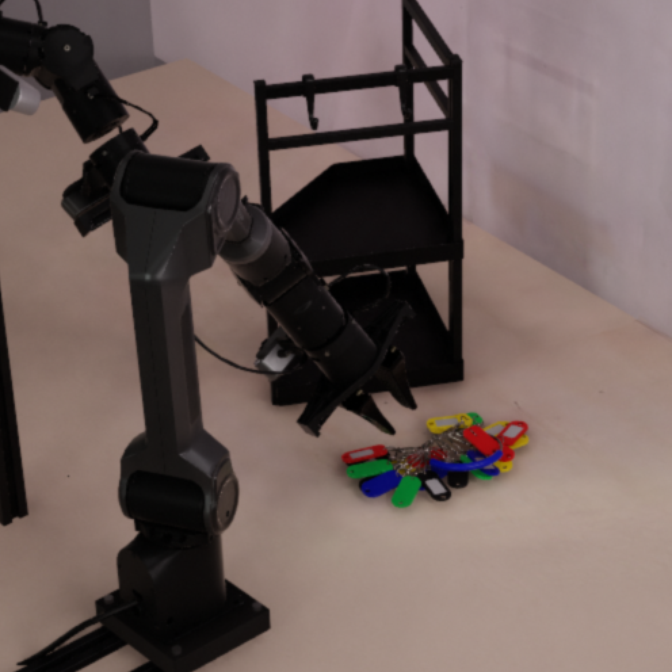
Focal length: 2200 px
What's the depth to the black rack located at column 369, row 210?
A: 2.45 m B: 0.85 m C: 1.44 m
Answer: A
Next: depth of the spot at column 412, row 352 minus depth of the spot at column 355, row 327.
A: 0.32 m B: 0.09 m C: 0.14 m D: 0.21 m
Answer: A
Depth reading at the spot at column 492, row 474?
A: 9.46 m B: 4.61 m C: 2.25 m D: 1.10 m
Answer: C
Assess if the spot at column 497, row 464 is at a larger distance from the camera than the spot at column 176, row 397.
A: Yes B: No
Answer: A
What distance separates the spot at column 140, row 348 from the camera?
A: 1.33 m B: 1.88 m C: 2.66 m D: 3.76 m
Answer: B
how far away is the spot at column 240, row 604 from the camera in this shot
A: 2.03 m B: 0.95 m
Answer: A
